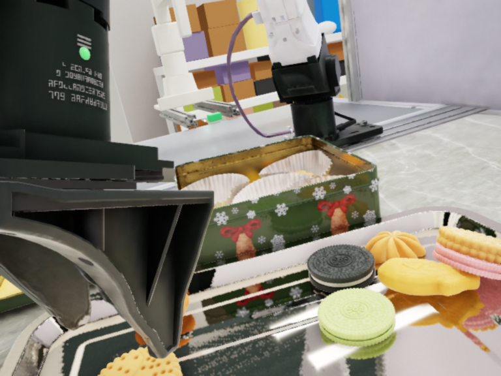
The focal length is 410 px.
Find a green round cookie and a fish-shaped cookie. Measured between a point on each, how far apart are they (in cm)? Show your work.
Green round cookie: pixel (364, 322), depth ≈ 22.8 cm
Fish-shaped cookie: pixel (425, 273), depth ≈ 24.3 cm
Offset across the image ≈ 4.7 cm
Depth offset = 24.3 - 22.8 = 1.5 cm
Distance = √(offset across the image² + depth offset²) = √(4.7² + 1.5²) = 4.9 cm
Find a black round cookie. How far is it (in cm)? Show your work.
Pixel: (346, 273)
Edge pixels: (308, 272), (374, 262)
Size in pixels = √((374 - 308)² + (272 - 262)²) = 67 px
Physical size ≈ 4.5 cm
Distance from the camera = focal length × physical size / size in pixels = 410 × 4.5 / 67 = 27.5 cm
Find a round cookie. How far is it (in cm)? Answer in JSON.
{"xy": [492, 246], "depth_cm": 23.9}
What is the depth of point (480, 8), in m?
0.628
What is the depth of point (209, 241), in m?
0.318
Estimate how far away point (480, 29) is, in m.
0.638
